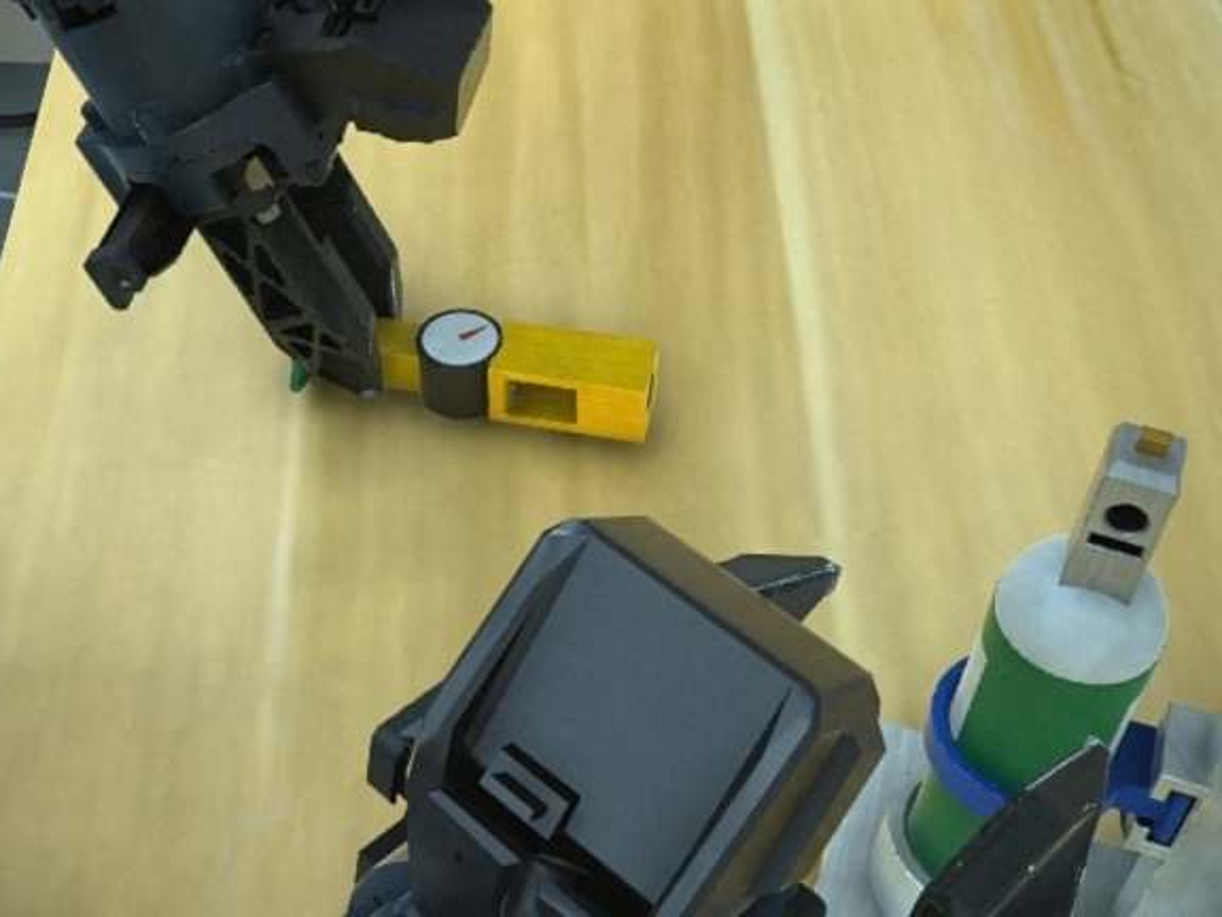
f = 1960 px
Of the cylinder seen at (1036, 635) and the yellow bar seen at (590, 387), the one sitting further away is the yellow bar.
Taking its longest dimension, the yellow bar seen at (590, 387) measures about 3 inches.
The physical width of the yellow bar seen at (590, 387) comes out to 1 inch.
